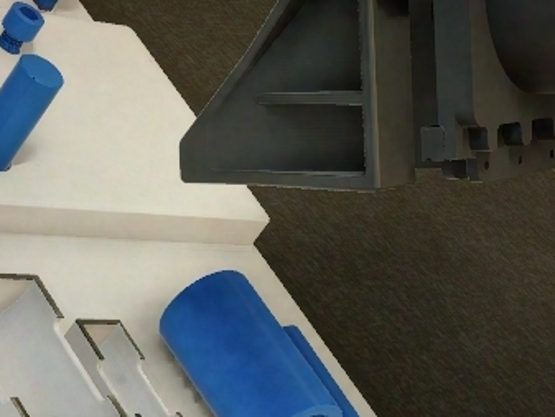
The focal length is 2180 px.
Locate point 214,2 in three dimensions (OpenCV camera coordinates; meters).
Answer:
(-0.027, -0.089, 0.939)

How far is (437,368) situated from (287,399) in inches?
6.26

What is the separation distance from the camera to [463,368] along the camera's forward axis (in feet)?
2.679

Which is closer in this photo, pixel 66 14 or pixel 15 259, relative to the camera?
pixel 15 259

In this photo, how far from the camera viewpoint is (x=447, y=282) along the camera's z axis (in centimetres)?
86.3

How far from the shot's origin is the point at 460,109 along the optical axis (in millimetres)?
558

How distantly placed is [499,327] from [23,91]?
0.860ft

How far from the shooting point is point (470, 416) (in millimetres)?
792

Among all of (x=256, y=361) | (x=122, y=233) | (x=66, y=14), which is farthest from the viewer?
(x=66, y=14)

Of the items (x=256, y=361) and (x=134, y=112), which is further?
(x=134, y=112)

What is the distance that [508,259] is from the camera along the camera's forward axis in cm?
91.2

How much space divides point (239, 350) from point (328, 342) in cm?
11.1

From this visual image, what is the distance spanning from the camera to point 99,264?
710 millimetres

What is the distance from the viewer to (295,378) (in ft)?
2.171

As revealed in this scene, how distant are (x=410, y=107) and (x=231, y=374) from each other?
0.126m

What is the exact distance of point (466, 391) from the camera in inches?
31.67

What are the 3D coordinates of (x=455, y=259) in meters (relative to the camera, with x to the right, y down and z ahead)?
(0.072, 0.021, 0.883)
